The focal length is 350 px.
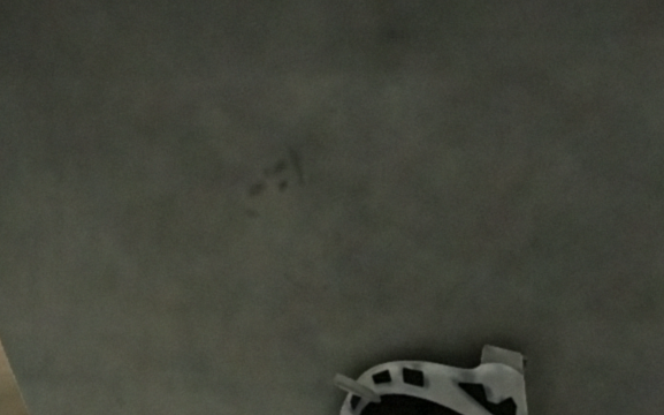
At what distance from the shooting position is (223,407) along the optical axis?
9.4 centimetres

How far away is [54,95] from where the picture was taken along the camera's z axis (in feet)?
0.270

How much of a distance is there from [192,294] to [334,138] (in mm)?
53

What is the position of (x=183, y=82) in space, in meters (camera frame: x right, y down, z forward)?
(-0.034, -0.027, 0.082)

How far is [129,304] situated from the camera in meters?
0.090

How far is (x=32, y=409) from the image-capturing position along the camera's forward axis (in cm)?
9.4

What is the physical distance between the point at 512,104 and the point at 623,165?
0.098ft

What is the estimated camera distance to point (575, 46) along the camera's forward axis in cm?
8.1

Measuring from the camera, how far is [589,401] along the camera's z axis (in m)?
0.093

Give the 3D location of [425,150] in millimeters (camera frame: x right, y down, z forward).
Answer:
(21, -12, 84)

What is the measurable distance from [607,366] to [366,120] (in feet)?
0.295

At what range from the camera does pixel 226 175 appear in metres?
0.085

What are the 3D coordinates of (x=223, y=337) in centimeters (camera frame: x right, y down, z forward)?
(-2.9, 3.5, 9.1)

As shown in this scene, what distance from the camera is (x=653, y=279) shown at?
0.290 ft

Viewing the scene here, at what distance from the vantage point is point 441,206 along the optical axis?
8.6cm

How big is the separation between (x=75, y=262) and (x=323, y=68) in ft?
0.258

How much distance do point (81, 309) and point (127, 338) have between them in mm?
14

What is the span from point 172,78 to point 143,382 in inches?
3.15
